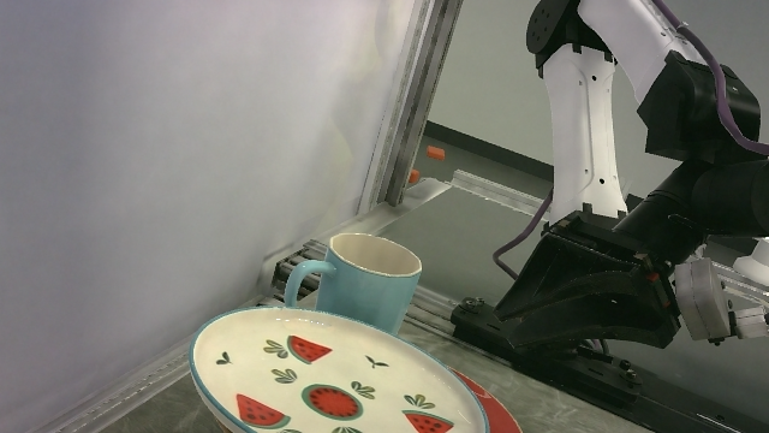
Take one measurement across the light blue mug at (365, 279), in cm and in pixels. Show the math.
Actual size ≈ 10.1 cm
Endpoints: (300, 263), (413, 292)
Apparent size = √((413 - 300)² + (292 - 263)²) = 117 px
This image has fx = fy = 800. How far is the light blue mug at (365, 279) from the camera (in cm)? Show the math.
Depth = focal length × actual size / apparent size = 800 × 10.1 / 117 = 69.1 cm
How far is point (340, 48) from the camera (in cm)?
85.6
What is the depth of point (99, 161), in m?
0.558
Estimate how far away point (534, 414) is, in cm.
72.4
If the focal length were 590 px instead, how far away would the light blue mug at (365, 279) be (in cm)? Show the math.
Depth = focal length × actual size / apparent size = 590 × 10.1 / 117 = 50.9 cm
